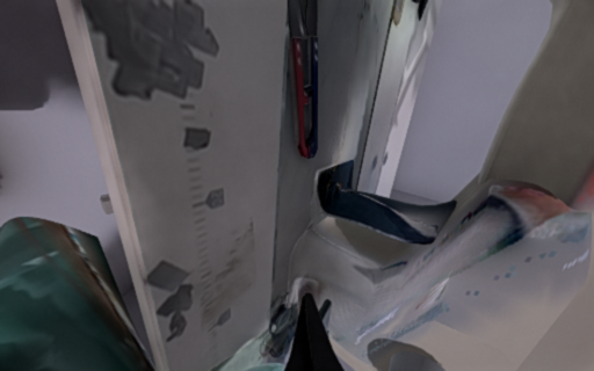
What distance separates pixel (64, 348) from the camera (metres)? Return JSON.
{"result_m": 0.149}
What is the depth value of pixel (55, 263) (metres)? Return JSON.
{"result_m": 0.165}
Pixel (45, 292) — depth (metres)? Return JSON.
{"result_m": 0.154}
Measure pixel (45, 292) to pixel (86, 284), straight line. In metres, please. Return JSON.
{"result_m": 0.028}
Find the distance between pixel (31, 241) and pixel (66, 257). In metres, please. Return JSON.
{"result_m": 0.034}
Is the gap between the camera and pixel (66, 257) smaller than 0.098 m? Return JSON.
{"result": false}
